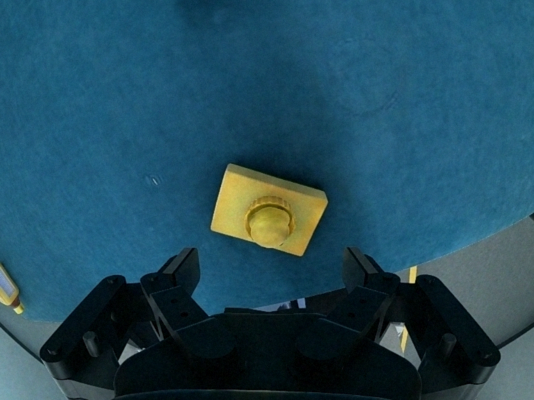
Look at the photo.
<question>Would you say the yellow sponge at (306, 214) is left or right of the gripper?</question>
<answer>right</answer>
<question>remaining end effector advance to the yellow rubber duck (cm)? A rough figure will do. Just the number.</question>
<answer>6</answer>
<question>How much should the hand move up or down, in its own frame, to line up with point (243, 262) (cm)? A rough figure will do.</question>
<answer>down 7</answer>
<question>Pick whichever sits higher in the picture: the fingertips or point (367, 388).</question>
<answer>the fingertips</answer>
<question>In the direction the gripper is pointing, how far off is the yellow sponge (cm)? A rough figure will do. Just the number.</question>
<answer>9</answer>
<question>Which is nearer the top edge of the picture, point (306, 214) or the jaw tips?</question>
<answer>point (306, 214)</answer>
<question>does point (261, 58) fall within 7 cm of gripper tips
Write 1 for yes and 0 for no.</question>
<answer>0</answer>
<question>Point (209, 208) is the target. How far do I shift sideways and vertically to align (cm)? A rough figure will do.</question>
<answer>left 7, then up 0</answer>
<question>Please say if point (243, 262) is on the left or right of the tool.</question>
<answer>left</answer>
